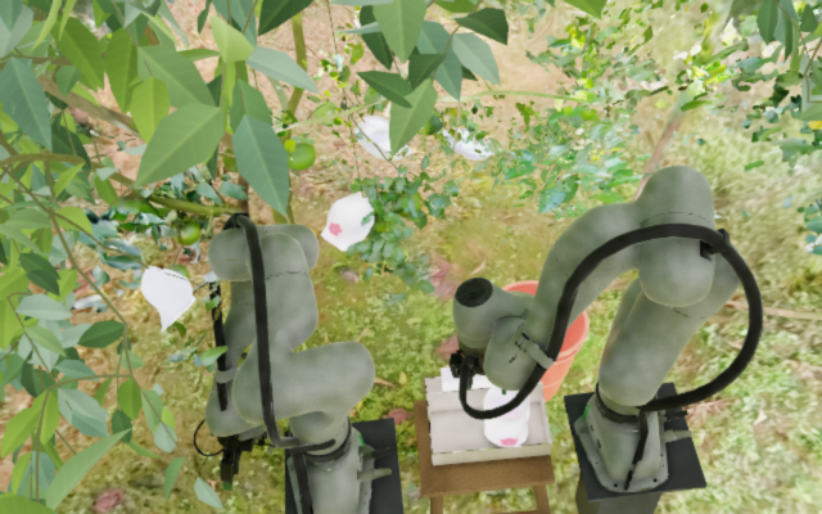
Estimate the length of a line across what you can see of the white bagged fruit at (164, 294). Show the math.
Actual size ≈ 8.1 cm
Endpoints: (150, 302), (190, 282)
Size in the image = √((190 − 150)² + (302 − 282)²) = 45 px
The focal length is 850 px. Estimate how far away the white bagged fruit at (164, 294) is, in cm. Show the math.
Distance from the camera = focal length × actual size / size in the image = 850 × 8.1 / 45 = 153.0 cm
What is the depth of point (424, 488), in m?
1.872
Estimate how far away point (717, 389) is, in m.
1.417
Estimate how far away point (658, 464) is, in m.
1.689
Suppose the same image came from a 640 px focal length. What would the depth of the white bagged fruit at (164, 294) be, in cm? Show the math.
Distance from the camera = focal length × actual size / size in the image = 640 × 8.1 / 45 = 115.2 cm
